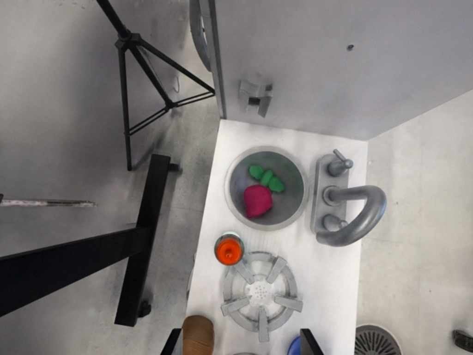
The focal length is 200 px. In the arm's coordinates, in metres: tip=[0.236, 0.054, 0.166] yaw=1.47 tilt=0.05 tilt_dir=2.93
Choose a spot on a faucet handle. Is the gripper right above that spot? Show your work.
Faucet handle: pixel (340, 165)
Spot straight below the gripper: (237, 263)
Error right in the picture ≈ 0.177 m
Error up in the picture ≈ 0.167 m
Picture right, in the arm's axes = (cos(yaw), sin(yaw)) = (cos(1.47), sin(1.47)) = (0.101, 0.995)
Picture up, in the arm's axes = (-sin(yaw), cos(yaw)) = (-0.995, 0.101)
Move = error right · picture right + error up · picture up = 0.177 · (0.101, 0.995) + 0.167 · (-0.995, 0.101) = (-0.148, 0.193) m
New position = tip + move = (0.236, 0.054) + (-0.148, 0.193) = (0.088, 0.247) m
Distance to move = √((-0.148)² + 0.193²) = 0.243 m
Lined up (within 0.02 m)? 0.243 ≥ 0.02, so no
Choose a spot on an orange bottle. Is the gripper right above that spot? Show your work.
Orange bottle: pixel (224, 254)
Spot straight below the gripper: (237, 263)
Error right in the picture ≈ -0.019 m
Error up in the picture ≈ 0.029 m
Picture right, in the arm's axes = (cos(yaw), sin(yaw)) = (cos(1.47), sin(1.47)) = (0.101, 0.995)
Picture up, in the arm's axes = (-sin(yaw), cos(yaw)) = (-0.995, 0.101)
Move = error right · picture right + error up · picture up = -0.019 · (0.101, 0.995) + 0.029 · (-0.995, 0.101) = (-0.031, -0.016) m
New position = tip + move = (0.236, 0.054) + (-0.031, -0.016) = (0.205, 0.038) m
Distance to move = √((-0.031)² + (-0.016)²) = 0.035 m
Lined up (within 0.02 m)? 0.035 ≥ 0.02, so no
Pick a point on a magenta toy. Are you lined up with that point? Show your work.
Magenta toy: pixel (263, 203)
Spot straight below the gripper: (237, 263)
Error right in the picture ≈ 0.051 m
Error up in the picture ≈ 0.103 m
Picture right, in the arm's axes = (cos(yaw), sin(yaw)) = (cos(1.47), sin(1.47)) = (0.101, 0.995)
Picture up, in the arm's axes = (-sin(yaw), cos(yaw)) = (-0.995, 0.101)
Move = error right · picture right + error up · picture up = 0.051 · (0.101, 0.995) + 0.103 · (-0.995, 0.101) = (-0.097, 0.061) m
New position = tip + move = (0.236, 0.054) + (-0.097, 0.061) = (0.139, 0.115) m
Distance to move = √((-0.097)² + 0.061²) = 0.115 m
Lined up (within 0.02 m)? 0.115 ≥ 0.02, so no
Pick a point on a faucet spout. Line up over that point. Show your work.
Faucet spout: pixel (372, 192)
Spot straight below the gripper: (237, 263)
Error right in the picture ≈ 0.160 m
Error up in the picture ≈ 0.113 m
Picture right, in the arm's axes = (cos(yaw), sin(yaw)) = (cos(1.47), sin(1.47)) = (0.101, 0.995)
Picture up, in the arm's axes = (-sin(yaw), cos(yaw)) = (-0.995, 0.101)
Move = error right · picture right + error up · picture up = 0.160 · (0.101, 0.995) + 0.113 · (-0.995, 0.101) = (-0.096, 0.171) m
New position = tip + move = (0.236, 0.054) + (-0.096, 0.171) = (0.140, 0.225) m
Distance to move = √((-0.096)² + 0.171²) = 0.196 m
Lined up already (within 0.02 m)? 0.196 ≥ 0.02, so no
